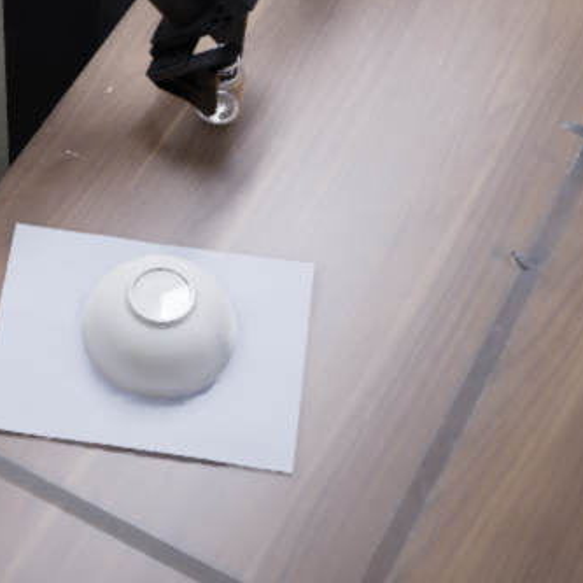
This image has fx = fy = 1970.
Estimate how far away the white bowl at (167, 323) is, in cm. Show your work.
Real size ≈ 13.1 cm
Opposite edges: (106, 276), (211, 381)
Size in pixels = √((211 − 106)² + (381 − 276)²) = 148 px
Distance from the camera = focal length × real size ÷ size in pixels = 1970 × 13.1 ÷ 148 = 174.4 cm
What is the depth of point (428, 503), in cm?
168.3
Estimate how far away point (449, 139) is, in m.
1.906
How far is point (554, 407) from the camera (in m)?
1.737
